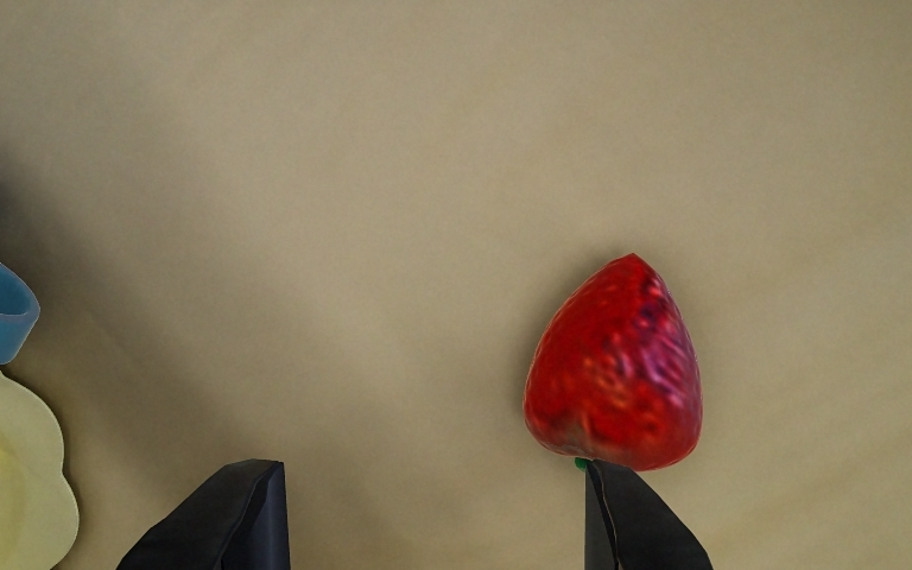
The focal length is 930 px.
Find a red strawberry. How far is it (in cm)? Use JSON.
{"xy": [647, 417], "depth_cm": 19.3}
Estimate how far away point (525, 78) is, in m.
0.21
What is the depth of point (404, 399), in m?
0.23
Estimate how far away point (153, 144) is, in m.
0.21
